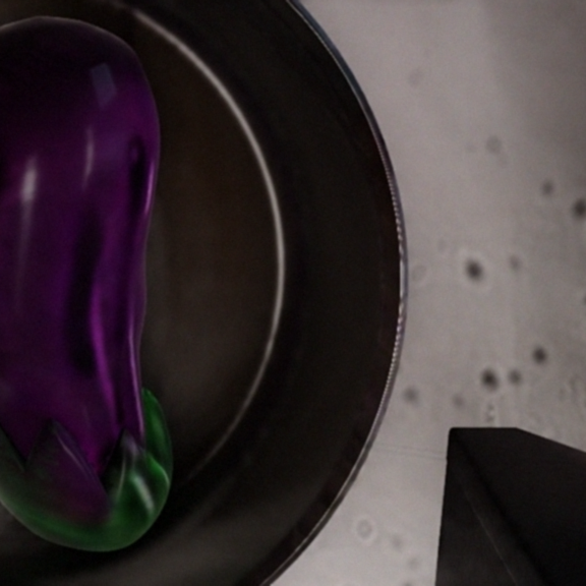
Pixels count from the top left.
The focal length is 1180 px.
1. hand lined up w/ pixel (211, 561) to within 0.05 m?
yep
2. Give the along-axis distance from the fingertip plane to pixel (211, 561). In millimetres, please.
37
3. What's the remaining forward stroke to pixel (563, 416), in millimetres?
83
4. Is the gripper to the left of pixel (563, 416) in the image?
yep
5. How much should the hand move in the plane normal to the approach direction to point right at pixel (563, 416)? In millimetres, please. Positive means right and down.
64, 27
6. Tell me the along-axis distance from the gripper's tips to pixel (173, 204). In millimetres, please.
63
